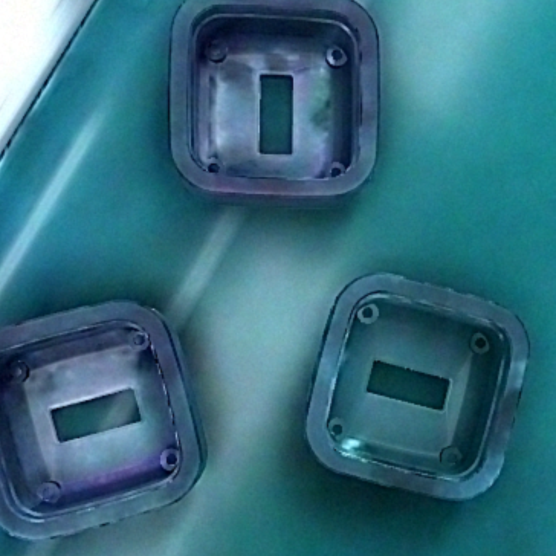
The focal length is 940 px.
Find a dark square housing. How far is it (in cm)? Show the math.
Position in the image: (463, 353)
Edge pixels: (391, 487), (441, 285)
Size in the image = √((441 − 391)² + (487 − 285)²) = 208 px
True size ≈ 3.1 cm
Depth = focal length × true size / size in the image = 940 × 3.1 / 208 = 14.0 cm
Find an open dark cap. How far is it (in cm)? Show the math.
Position in the image: (208, 35)
Edge pixels: (168, 97), (380, 97)
Size in the image = 380 − 168 = 212 px
True size ≈ 3.1 cm
Depth = focal length × true size / size in the image = 940 × 3.1 / 212 = 13.7 cm
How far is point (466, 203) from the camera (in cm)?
16.0
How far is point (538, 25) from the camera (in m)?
0.16
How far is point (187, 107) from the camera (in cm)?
13.9
